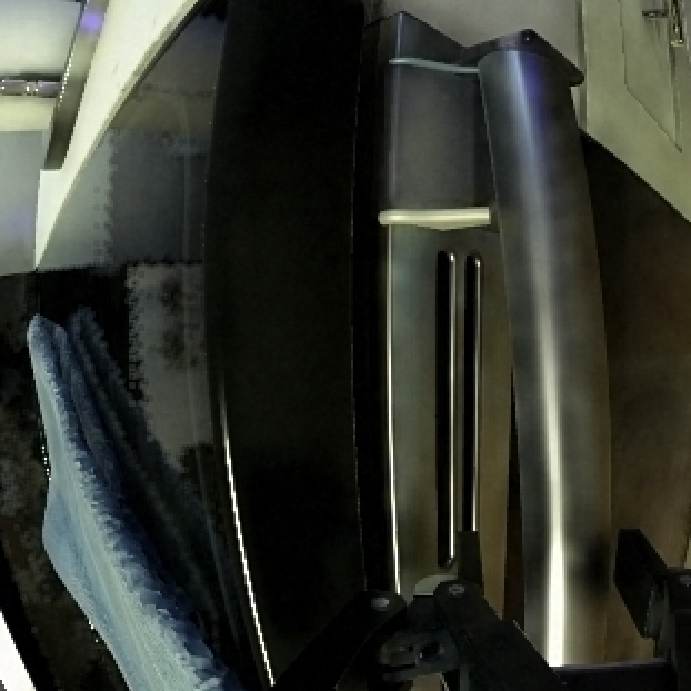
- closest between the paper towel holder seen at (x=63, y=125) and the point at (x=581, y=172): the point at (x=581, y=172)
- the point at (x=578, y=492) depth: 4.6 inches
- estimated depth of the light blue towel seen at (x=156, y=616): 5.3 inches
- the point at (x=658, y=407) z distance from camera: 12.8 inches
- estimated 3D distance, the light blue towel seen at (x=156, y=616) to the paper towel holder seen at (x=63, y=125): 12.7 inches
- depth reading for the point at (x=307, y=541): 4.8 inches
- farthest of the point at (x=683, y=676) and the point at (x=247, y=285): the point at (x=247, y=285)
- the point at (x=225, y=687) distance from viewpoint: 4.5 inches
